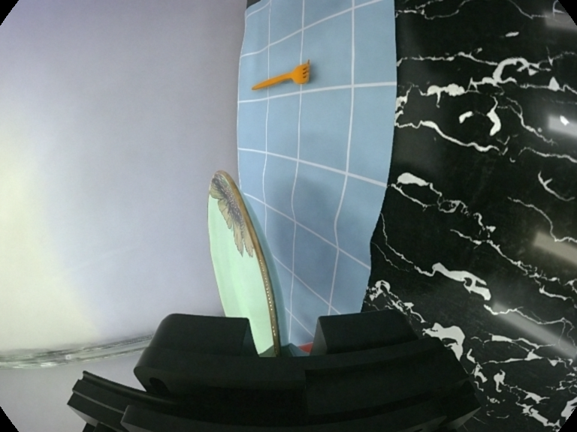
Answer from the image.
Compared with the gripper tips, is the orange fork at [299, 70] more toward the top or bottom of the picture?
Top
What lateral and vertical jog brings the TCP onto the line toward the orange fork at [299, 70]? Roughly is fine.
Right by 0.02 m, up by 0.21 m
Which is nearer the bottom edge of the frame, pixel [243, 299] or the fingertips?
The fingertips
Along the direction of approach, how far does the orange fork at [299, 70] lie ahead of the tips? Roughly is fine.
Around 0.17 m
